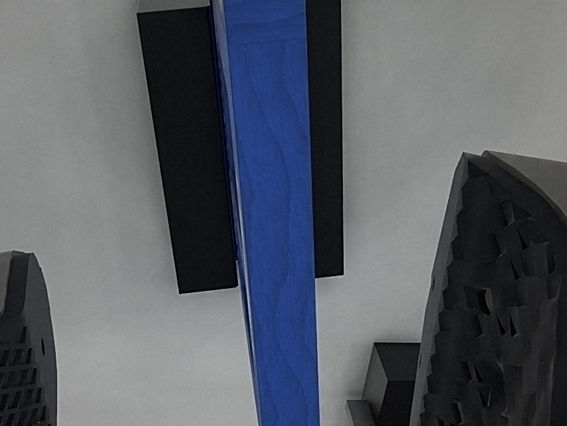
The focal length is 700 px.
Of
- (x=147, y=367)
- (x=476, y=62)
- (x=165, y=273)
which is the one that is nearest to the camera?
(x=476, y=62)

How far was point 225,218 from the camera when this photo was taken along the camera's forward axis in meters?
0.24

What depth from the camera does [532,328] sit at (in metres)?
0.05

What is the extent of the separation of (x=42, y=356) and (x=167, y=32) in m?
0.14

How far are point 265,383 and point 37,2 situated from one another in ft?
0.45

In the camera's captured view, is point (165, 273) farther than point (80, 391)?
No

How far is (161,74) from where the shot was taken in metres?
0.21

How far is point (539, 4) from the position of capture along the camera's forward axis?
242 millimetres

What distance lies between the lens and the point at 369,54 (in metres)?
0.24

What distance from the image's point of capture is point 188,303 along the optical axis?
0.930 ft

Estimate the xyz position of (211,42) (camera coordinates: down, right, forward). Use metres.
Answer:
(-0.051, -0.021, 0.209)

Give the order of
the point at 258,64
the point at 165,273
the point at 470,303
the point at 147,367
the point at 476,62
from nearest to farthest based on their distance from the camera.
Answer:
the point at 470,303 → the point at 258,64 → the point at 476,62 → the point at 165,273 → the point at 147,367

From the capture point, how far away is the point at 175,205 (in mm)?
233

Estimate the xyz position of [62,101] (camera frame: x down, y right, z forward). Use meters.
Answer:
(-0.038, -0.075, 0.236)

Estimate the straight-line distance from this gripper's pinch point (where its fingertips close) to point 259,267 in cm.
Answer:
6.3

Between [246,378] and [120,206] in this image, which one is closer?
[120,206]

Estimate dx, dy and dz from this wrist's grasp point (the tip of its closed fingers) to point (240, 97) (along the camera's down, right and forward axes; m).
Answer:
(-0.032, -0.002, 0.043)

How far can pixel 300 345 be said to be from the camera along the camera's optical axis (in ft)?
0.55

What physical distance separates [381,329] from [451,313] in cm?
23.9

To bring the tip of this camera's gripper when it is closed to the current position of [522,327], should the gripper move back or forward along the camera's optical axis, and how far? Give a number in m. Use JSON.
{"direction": "back", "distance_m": 0.036}

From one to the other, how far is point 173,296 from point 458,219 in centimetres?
22.7

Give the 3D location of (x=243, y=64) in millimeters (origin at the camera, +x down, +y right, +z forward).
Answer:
(-28, -8, 133)

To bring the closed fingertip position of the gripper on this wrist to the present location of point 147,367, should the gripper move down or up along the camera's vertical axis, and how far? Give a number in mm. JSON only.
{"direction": "down", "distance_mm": 56}

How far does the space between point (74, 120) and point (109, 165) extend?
0.02 meters

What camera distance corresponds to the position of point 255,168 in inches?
5.67

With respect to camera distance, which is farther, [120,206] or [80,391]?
[80,391]
